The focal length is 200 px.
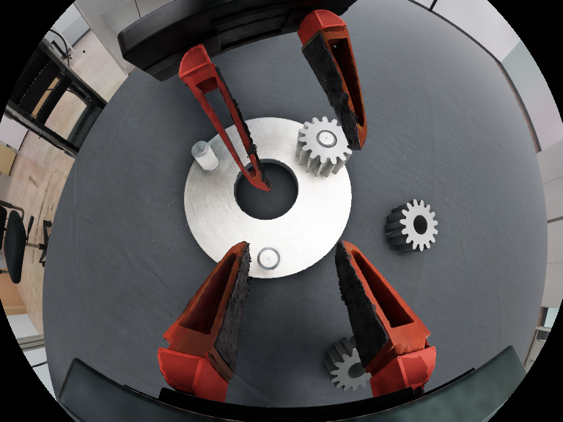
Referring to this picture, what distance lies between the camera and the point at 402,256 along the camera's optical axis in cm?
15.4

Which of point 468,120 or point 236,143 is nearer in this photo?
point 236,143

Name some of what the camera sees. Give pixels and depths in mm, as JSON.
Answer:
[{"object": "gear", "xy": [407, 223], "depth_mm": 135}]

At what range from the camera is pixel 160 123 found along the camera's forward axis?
18.0cm

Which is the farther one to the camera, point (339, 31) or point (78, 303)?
point (78, 303)

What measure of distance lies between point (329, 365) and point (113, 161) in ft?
0.95

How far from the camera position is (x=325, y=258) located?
153 millimetres

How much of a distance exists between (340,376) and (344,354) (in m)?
0.02

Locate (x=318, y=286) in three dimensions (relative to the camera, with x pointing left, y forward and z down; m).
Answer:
(-0.029, 0.149, 0.058)

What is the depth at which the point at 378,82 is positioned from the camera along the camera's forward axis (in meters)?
0.20

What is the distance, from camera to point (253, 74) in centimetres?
19.5

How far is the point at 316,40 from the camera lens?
0.225ft

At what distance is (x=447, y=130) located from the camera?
18.7 cm

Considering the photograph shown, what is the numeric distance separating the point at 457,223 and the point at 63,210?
0.48m

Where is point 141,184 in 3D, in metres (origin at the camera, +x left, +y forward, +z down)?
(0.136, 0.165, -0.025)

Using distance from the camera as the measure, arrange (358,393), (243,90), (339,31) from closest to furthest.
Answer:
(339,31) < (358,393) < (243,90)

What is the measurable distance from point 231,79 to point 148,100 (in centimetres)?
10.9

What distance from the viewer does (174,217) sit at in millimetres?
158
